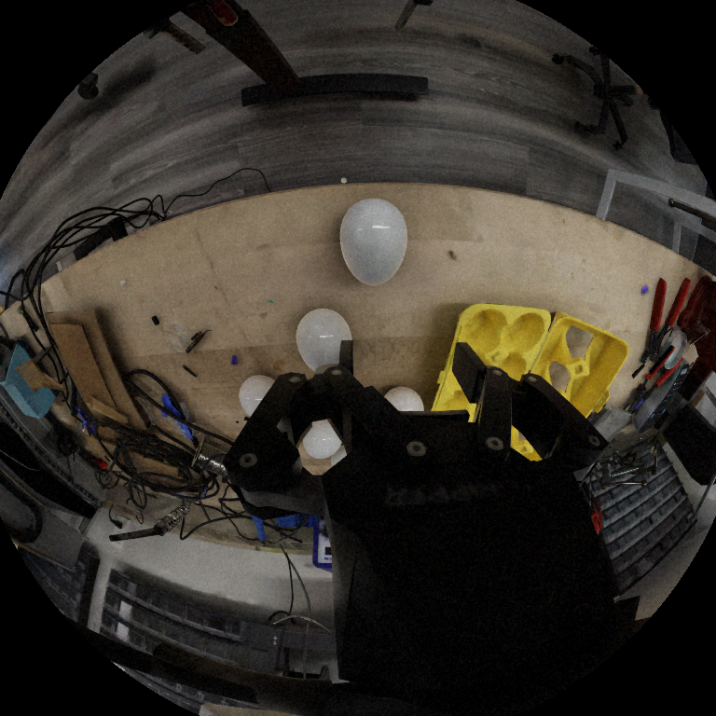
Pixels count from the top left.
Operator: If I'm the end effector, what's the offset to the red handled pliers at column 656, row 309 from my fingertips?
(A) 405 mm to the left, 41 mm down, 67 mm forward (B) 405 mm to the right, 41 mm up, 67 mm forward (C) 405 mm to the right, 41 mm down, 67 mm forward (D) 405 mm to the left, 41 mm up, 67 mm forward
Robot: (B)
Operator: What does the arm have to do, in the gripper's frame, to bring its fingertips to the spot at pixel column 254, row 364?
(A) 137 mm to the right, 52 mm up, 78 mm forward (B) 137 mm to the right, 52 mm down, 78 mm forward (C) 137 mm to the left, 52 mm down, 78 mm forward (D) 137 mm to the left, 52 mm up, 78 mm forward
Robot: (C)
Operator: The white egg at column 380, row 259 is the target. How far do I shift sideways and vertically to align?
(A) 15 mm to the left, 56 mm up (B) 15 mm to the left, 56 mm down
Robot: (A)
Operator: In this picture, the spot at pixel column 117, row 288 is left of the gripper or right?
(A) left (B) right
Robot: (A)
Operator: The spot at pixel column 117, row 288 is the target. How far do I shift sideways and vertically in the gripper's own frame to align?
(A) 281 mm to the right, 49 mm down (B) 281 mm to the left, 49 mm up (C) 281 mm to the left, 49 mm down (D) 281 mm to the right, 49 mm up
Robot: (B)
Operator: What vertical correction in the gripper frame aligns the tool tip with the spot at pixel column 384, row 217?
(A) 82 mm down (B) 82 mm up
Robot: (B)
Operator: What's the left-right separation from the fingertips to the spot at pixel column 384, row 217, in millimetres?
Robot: 14 mm to the left
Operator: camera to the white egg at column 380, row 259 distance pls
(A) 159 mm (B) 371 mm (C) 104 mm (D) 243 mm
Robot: (A)
